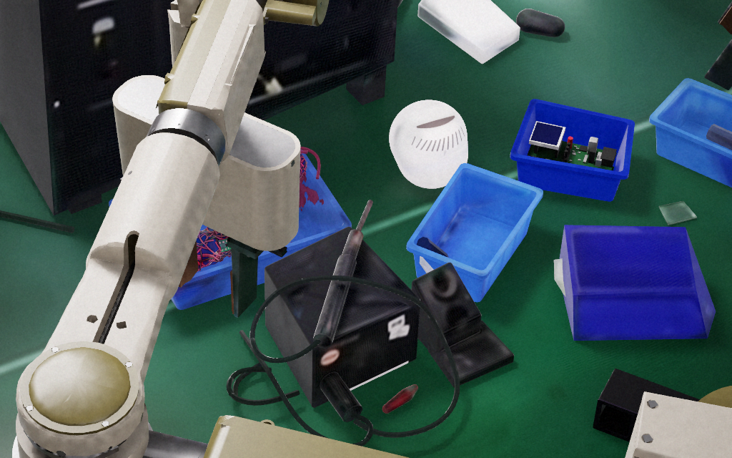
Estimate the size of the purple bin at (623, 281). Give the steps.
Actual span ≈ 14.5 cm
Edges: (556, 282), (705, 282)
Span in pixels = 705 - 556 = 149 px
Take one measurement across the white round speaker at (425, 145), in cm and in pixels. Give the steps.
Actual span ≈ 8.1 cm
Edges: (396, 161), (465, 126)
Span in pixels = √((465 - 396)² + (161 - 126)²) = 77 px
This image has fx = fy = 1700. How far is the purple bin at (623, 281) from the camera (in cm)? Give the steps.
Distance = focal length × actual span / span in pixels = 1700 × 14.5 / 149 = 165.4 cm
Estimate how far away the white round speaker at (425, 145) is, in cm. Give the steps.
Distance = focal length × actual span / span in pixels = 1700 × 8.1 / 77 = 178.8 cm
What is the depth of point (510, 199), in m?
1.743
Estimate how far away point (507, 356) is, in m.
1.609
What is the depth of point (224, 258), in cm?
170.9
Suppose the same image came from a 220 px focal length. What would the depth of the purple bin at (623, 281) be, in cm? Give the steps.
Distance = focal length × actual span / span in pixels = 220 × 14.5 / 149 = 21.4 cm
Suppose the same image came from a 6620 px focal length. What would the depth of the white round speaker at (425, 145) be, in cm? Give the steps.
Distance = focal length × actual span / span in pixels = 6620 × 8.1 / 77 = 696.4 cm
